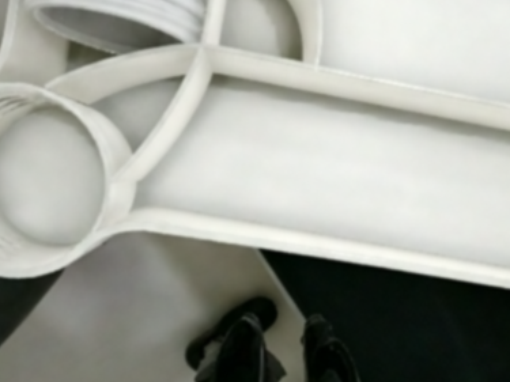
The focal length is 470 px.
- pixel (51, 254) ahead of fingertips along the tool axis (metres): 0.042
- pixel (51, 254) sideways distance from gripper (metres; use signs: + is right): -0.078
